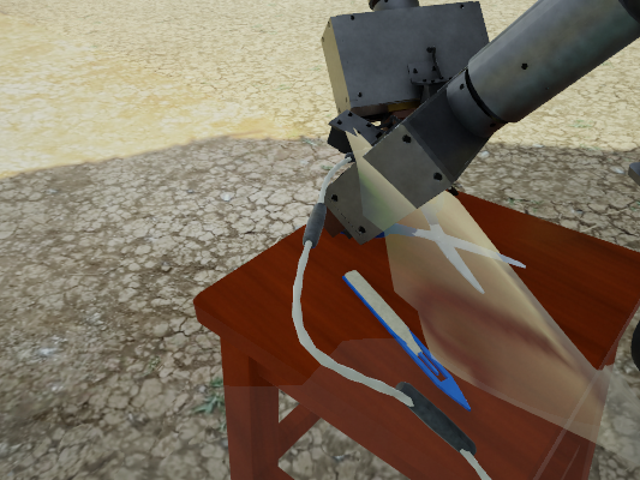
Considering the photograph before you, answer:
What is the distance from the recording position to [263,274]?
437 mm

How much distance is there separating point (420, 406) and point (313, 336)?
0.184m

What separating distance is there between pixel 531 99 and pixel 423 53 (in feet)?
0.666

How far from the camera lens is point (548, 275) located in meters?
0.417

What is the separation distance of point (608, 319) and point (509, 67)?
19.0cm

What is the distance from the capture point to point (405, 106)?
1.595ft

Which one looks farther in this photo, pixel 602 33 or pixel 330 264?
pixel 330 264

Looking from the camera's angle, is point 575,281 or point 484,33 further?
point 484,33

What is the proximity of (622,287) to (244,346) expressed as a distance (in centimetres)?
27.7

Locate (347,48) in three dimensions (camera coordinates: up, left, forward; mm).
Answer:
(164, -24, 478)

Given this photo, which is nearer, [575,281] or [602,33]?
[602,33]

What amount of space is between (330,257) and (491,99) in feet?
0.614

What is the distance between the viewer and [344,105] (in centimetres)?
49.0

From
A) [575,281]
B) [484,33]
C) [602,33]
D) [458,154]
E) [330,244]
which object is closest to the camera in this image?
[602,33]

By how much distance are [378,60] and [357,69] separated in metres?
0.022

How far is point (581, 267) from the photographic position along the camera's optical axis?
42.3 cm

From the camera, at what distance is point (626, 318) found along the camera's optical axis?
37.8cm

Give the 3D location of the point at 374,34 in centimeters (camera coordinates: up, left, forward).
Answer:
(17.9, -4.7, 48.4)

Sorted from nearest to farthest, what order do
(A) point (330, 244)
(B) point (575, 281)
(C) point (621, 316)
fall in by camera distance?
(C) point (621, 316) → (B) point (575, 281) → (A) point (330, 244)

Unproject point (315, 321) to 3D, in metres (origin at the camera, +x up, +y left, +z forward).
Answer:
(-0.057, 0.003, 0.390)

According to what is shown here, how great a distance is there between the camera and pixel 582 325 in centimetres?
37.2

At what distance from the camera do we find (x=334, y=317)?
1.287 feet

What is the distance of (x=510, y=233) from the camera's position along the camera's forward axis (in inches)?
18.30
